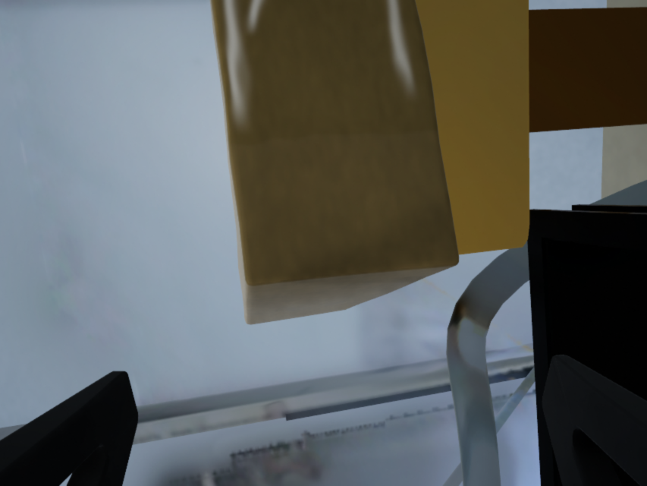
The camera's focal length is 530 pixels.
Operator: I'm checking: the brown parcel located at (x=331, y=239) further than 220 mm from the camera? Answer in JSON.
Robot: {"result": false}
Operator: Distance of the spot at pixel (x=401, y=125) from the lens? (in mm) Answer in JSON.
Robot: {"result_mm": 157}
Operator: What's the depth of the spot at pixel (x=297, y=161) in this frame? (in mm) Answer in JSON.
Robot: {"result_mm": 151}
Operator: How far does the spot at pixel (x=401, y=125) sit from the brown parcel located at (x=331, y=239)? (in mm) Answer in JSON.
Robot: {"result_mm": 41}
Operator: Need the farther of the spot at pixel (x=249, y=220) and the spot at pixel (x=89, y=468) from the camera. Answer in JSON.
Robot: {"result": "spot at pixel (x=249, y=220)"}
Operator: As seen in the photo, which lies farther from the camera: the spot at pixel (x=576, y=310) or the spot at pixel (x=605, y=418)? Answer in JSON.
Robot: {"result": "spot at pixel (x=576, y=310)"}
